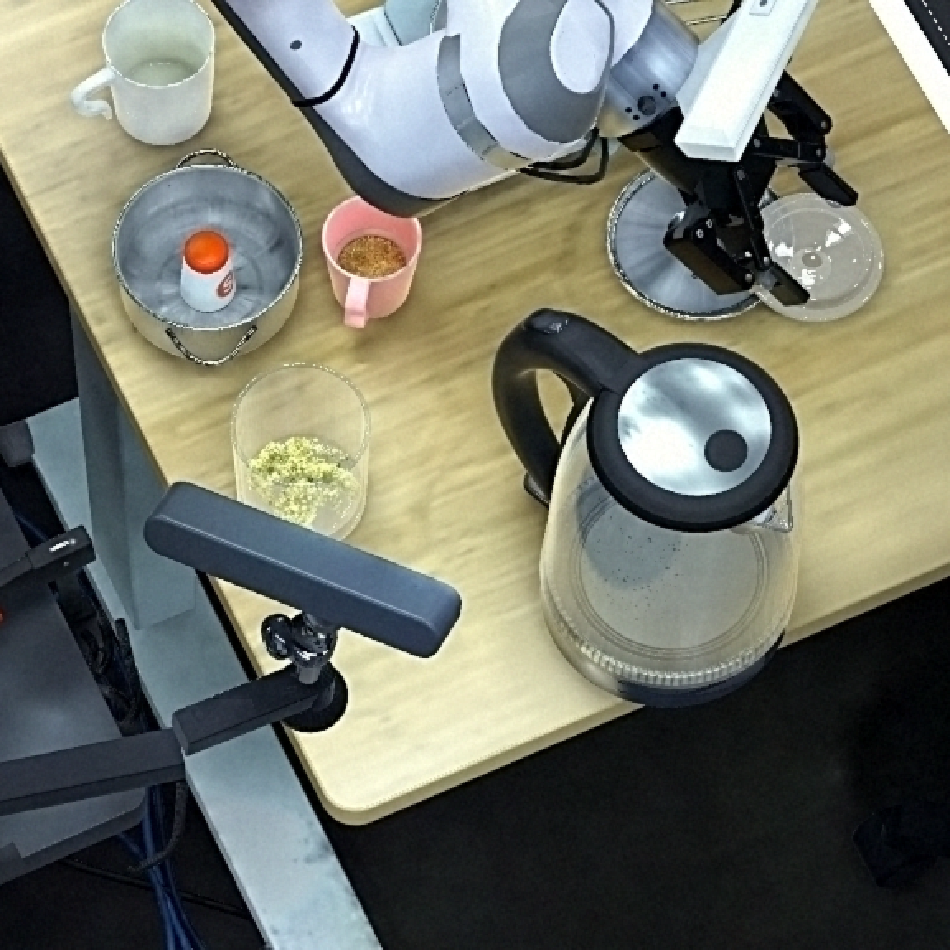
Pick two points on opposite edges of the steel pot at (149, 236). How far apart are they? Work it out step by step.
Real span ≈ 12.6 cm
Edges: (138, 330), (278, 190)
Span in the image = √((278 - 138)² + (330 - 190)²) = 198 px
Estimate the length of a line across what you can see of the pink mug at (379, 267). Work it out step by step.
Real span ≈ 5.8 cm
Edges: (324, 252), (412, 277)
Span in the image = √((412 - 324)² + (277 - 252)²) = 91 px
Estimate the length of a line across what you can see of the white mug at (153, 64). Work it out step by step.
Real span ≈ 7.9 cm
Edges: (102, 42), (212, 90)
Span in the image = √((212 - 102)² + (90 - 42)²) = 120 px
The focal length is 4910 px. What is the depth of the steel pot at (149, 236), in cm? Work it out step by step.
Depth = focal length · real span / span in the image = 4910 · 12.6 / 198 = 312.5 cm
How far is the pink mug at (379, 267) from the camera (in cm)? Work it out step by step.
Depth = focal length · real span / span in the image = 4910 · 5.8 / 91 = 312.9 cm
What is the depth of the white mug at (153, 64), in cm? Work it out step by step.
Depth = focal length · real span / span in the image = 4910 · 7.9 / 120 = 323.2 cm
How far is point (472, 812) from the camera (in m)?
3.802
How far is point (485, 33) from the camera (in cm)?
292.0
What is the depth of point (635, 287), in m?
3.153
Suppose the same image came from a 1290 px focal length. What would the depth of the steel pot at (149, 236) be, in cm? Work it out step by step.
Depth = focal length · real span / span in the image = 1290 · 12.6 / 198 = 82.1 cm
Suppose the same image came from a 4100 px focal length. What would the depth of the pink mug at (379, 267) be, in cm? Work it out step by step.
Depth = focal length · real span / span in the image = 4100 · 5.8 / 91 = 261.3 cm
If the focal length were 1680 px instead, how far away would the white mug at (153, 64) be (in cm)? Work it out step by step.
Depth = focal length · real span / span in the image = 1680 · 7.9 / 120 = 110.6 cm
